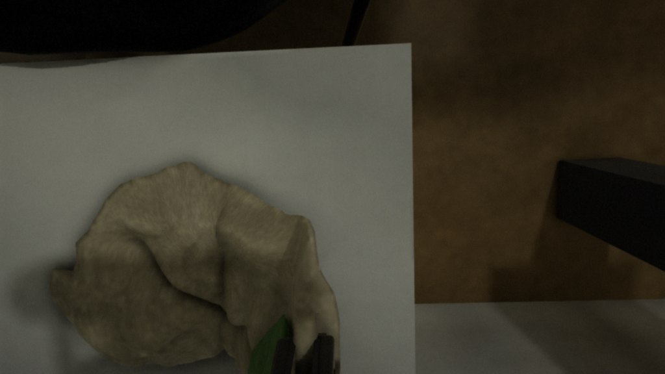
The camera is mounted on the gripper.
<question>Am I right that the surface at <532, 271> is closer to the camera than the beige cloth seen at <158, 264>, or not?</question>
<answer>nope</answer>
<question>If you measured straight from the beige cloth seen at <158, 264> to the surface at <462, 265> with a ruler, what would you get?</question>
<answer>87.0 centimeters</answer>
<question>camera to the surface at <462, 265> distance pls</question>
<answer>100.6 centimeters</answer>
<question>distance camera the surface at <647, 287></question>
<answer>101.6 centimeters</answer>
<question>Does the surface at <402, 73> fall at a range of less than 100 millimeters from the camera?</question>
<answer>nope</answer>
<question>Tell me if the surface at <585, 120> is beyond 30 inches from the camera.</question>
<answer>yep</answer>
